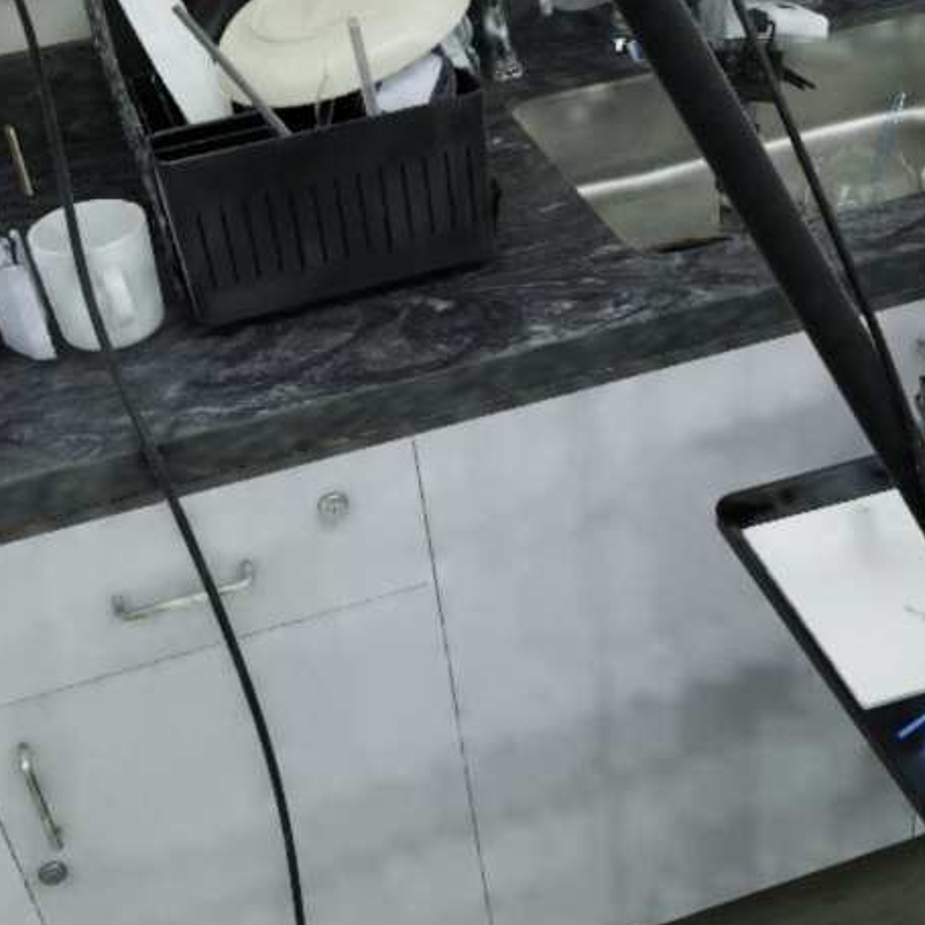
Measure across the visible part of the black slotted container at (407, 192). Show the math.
Actual size ≈ 25.4 cm
Opposite edges: (172, 231), (487, 162)
Size in the image = √((487 − 172)² + (231 − 162)²) = 322 px
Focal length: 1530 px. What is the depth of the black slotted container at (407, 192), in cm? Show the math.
Depth = focal length × actual size / size in the image = 1530 × 25.4 / 322 = 120.7 cm
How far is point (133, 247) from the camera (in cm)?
119.7
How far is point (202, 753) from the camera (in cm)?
130.5
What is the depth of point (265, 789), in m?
1.35
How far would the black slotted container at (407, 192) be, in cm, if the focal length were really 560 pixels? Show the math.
Depth = focal length × actual size / size in the image = 560 × 25.4 / 322 = 44.2 cm
